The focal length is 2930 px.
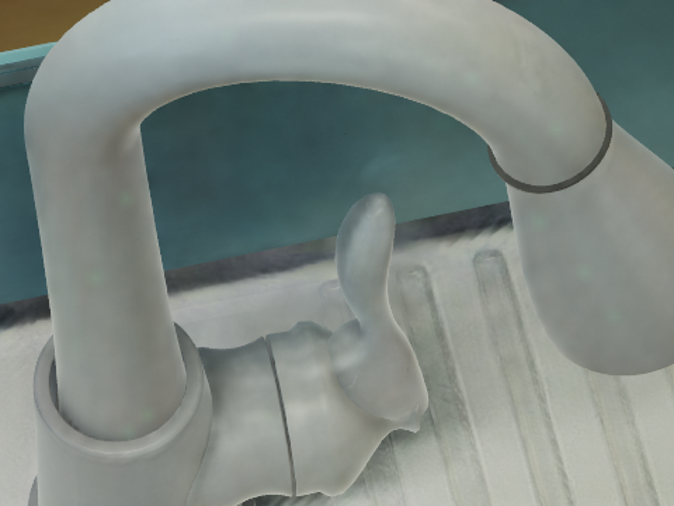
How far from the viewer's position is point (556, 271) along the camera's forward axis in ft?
1.655

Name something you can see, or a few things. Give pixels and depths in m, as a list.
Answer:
- gray faucet (618, 257): 0.500 m

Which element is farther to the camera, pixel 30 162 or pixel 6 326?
pixel 6 326

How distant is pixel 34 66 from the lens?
51.8 cm

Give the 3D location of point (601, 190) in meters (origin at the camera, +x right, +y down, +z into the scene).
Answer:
(0.044, -0.010, 0.489)

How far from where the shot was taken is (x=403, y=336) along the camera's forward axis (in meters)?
0.599

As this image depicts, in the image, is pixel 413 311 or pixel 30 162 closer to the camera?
pixel 30 162

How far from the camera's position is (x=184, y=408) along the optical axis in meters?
0.579

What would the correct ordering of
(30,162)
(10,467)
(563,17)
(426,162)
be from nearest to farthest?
(30,162) < (563,17) < (426,162) < (10,467)

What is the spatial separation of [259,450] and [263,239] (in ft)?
0.159

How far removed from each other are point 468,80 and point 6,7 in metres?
0.154

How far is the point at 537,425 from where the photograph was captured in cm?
66.1

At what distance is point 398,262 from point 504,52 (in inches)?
8.64

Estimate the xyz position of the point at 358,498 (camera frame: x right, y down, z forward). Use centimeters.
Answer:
(0.5, 5.4, 65.0)

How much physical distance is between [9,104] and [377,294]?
8.5cm

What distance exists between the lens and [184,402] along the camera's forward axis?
22.80 inches

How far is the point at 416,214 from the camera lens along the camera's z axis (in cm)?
62.6

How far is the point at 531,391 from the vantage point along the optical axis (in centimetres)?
66.5
